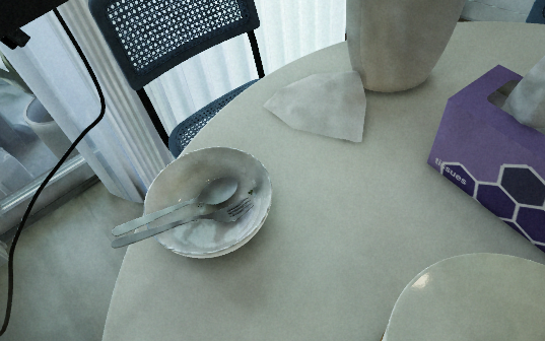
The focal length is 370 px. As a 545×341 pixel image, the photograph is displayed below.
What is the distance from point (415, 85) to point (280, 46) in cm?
111.3

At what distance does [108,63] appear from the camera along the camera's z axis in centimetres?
110.4

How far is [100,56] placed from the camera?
1053mm

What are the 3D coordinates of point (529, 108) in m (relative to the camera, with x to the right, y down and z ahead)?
(0.291, -0.071, 0.422)

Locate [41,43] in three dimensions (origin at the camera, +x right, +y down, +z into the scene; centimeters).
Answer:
(-61.8, -34.0, 95.0)

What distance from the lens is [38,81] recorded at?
1085 millimetres

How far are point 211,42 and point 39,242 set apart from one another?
1.094m

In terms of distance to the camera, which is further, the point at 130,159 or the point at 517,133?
the point at 130,159

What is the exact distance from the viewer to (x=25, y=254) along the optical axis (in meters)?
1.443

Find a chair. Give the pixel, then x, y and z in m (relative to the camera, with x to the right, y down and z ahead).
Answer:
[132,73], at (-0.374, -0.259, 0.959)

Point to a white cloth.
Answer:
(334,105)

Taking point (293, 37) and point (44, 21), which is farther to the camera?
point (293, 37)

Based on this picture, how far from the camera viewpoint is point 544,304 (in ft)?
1.011

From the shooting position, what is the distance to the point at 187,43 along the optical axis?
103.9 cm

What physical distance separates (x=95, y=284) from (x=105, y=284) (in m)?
0.035

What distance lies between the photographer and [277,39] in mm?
1660

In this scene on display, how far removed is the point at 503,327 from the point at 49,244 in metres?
1.599

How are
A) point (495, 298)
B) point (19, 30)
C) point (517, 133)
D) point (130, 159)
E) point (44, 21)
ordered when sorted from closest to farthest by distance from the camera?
point (495, 298) → point (517, 133) → point (19, 30) → point (44, 21) → point (130, 159)

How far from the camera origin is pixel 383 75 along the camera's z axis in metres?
0.636
